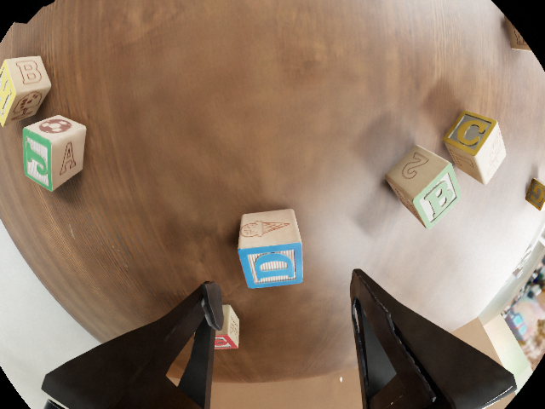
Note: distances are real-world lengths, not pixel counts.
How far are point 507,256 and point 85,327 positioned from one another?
68.3cm

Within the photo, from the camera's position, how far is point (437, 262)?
0.166 metres

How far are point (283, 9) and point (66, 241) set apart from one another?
0.741 feet

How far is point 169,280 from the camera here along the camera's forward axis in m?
0.150

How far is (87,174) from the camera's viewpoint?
0.334 feet

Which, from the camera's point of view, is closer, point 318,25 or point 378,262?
point 318,25

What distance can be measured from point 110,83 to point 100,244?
0.116 meters

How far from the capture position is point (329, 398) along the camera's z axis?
0.280 meters

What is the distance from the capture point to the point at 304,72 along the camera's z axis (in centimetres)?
8.6

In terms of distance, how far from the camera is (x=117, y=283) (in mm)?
153

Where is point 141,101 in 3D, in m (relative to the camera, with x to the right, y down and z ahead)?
(-0.065, -0.051, 0.087)

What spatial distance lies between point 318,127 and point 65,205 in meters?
0.181

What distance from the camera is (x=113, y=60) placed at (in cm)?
7.2

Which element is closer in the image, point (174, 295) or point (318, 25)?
point (318, 25)

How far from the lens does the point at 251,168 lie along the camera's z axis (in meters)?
0.110

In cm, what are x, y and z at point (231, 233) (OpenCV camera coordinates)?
(-2.5, 1.7, 12.9)

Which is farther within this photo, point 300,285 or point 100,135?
point 300,285
